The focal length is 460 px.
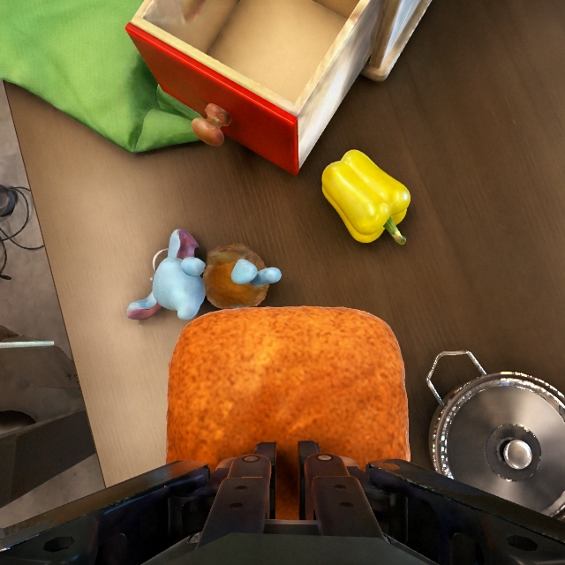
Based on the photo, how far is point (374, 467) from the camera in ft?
0.434

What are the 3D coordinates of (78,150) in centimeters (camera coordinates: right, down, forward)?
(-15.7, -10.1, 35.2)

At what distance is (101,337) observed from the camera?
0.333 meters

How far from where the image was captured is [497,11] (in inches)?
14.39

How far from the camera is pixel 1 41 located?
1.127 feet

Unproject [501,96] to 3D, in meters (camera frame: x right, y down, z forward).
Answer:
(0.170, -0.144, 0.356)

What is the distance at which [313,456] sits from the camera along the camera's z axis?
140mm

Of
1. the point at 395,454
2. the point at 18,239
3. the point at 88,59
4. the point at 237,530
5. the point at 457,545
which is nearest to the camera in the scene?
the point at 237,530

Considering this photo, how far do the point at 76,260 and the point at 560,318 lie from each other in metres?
0.357

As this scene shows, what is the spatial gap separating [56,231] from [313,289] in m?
0.197

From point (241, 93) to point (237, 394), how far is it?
0.172m

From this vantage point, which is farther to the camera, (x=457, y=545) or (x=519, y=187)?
(x=519, y=187)

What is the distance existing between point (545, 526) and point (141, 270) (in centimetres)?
29.6

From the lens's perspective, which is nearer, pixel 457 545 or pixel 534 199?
pixel 457 545

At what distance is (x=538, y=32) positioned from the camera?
36.3cm

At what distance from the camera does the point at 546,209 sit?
1.127 ft

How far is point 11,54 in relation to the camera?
0.342 meters
